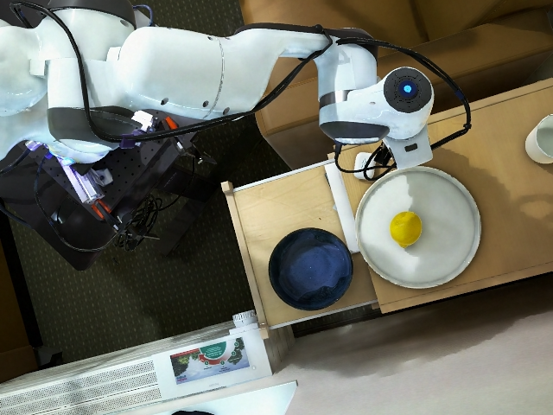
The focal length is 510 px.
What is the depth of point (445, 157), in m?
1.114
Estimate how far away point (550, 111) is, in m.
1.080
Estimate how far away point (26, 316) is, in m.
2.003
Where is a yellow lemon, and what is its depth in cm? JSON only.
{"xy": [401, 225], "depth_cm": 105.3}
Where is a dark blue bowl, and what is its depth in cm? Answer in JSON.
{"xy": [300, 281], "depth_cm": 117.3}
